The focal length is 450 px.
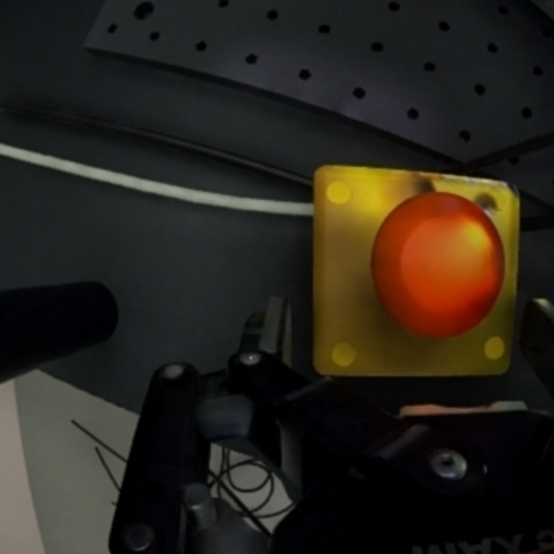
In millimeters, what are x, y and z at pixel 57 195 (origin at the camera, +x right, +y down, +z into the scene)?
(-113, -42, 209)

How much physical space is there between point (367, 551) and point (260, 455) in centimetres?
5.0

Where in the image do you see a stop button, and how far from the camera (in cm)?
(455, 268), 10.6 cm

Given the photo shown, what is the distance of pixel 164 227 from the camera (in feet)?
0.672

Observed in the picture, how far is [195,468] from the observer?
0.303ft

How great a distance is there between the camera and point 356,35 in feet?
0.598

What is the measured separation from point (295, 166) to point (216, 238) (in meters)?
0.048

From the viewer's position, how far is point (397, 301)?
0.364ft

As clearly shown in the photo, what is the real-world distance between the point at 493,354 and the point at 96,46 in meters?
0.225

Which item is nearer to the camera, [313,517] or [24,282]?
[313,517]

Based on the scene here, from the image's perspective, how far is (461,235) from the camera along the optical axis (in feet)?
0.346

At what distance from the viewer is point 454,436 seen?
0.268 ft

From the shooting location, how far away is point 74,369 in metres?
0.212

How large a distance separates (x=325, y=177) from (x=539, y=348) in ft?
0.306

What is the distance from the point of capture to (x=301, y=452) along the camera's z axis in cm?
8.8

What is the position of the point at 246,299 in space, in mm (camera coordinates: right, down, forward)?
(-14, 10, 202)

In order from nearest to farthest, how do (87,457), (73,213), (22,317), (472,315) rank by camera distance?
(472,315) → (22,317) → (73,213) → (87,457)

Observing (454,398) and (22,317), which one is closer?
(22,317)
